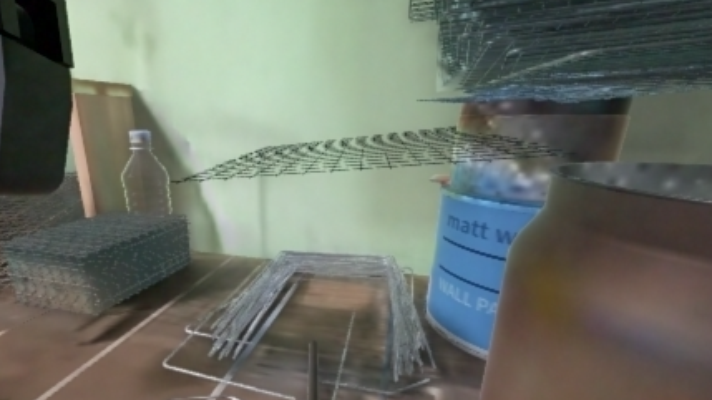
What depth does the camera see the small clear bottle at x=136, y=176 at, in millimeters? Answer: 398
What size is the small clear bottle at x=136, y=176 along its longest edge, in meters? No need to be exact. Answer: 0.07
